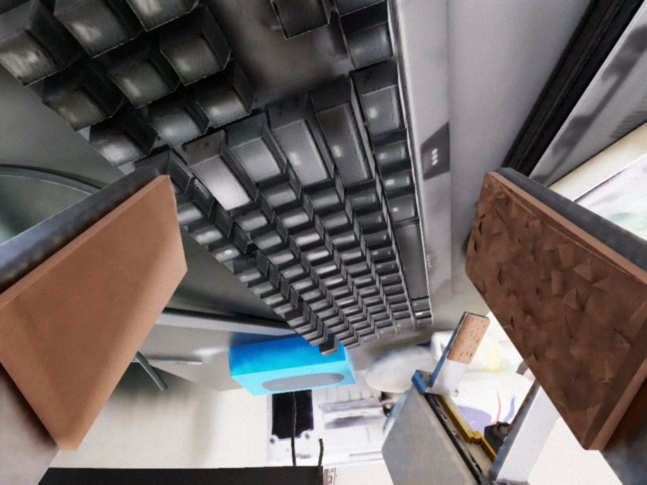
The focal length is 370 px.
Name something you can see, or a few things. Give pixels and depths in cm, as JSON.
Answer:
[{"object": "black laptop", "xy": [565, 82], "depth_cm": 16.9}]

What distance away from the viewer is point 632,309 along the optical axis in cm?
4.2

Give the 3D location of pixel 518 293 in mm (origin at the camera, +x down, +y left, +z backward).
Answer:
(9, -35, -66)

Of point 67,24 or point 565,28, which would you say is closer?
point 67,24

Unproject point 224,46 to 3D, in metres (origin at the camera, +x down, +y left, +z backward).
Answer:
(-0.067, 0.034, -0.125)

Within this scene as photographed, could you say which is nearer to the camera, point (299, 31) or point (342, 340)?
point (299, 31)

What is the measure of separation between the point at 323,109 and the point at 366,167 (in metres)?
0.04

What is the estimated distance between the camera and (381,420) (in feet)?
2.04

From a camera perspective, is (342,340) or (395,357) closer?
(342,340)

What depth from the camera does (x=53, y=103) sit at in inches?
4.77

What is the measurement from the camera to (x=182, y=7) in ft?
0.35

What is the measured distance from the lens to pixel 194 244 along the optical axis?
0.26 metres

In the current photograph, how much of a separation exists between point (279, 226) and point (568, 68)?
0.15 m

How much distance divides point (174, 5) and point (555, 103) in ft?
0.56

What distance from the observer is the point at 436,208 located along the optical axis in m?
0.24

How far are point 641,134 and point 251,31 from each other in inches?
7.28

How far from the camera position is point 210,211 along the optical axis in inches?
7.08

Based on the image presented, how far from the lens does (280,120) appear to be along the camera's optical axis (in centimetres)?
14.7
